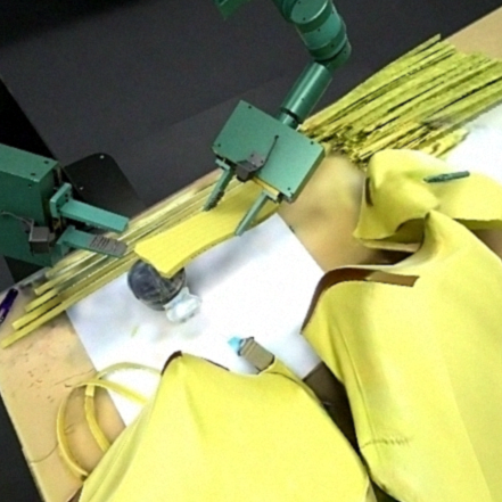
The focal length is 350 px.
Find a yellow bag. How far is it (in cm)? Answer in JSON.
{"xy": [203, 460], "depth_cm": 38.8}
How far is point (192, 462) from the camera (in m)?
0.384
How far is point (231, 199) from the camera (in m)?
0.602
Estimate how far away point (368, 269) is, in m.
0.517
